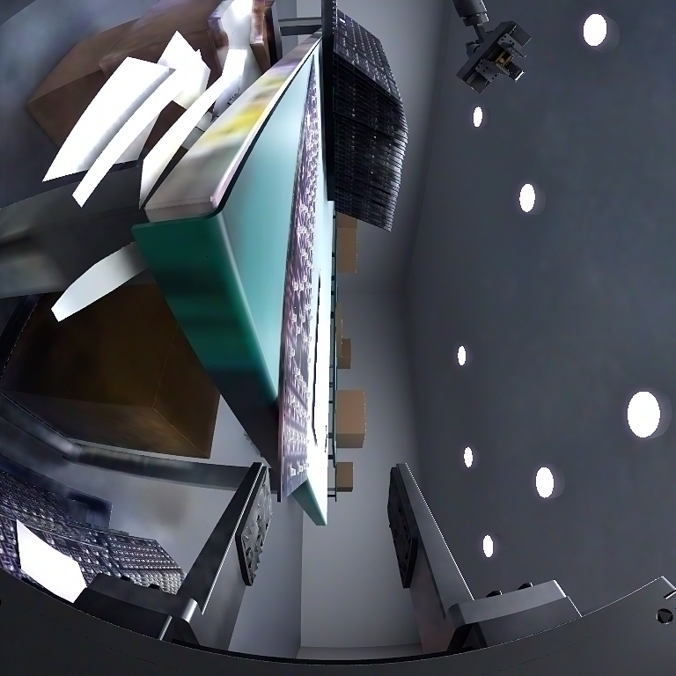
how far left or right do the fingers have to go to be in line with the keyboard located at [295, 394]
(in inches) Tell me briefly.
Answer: 0.8 in left, more or less.
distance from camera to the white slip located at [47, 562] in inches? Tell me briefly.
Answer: It's 8.0 in away.
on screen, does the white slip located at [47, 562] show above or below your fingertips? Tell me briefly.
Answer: In the 2D image, the white slip located at [47, 562] is below the fingertips.
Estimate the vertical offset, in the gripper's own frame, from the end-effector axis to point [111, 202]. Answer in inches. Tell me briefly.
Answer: Shift 5.1 in up.
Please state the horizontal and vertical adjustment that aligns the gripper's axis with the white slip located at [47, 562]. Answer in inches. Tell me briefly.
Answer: You'd move 11.5 in left and 7.0 in down.
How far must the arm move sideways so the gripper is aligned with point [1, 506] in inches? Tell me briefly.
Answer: It comes to 15.3 in left.
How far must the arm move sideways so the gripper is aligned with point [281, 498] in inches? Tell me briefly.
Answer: Around 0.8 in left.
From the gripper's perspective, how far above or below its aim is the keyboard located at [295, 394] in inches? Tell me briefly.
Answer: Just 0.8 in up.
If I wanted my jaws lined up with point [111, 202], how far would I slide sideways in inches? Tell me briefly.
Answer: Roughly 4.5 in left.
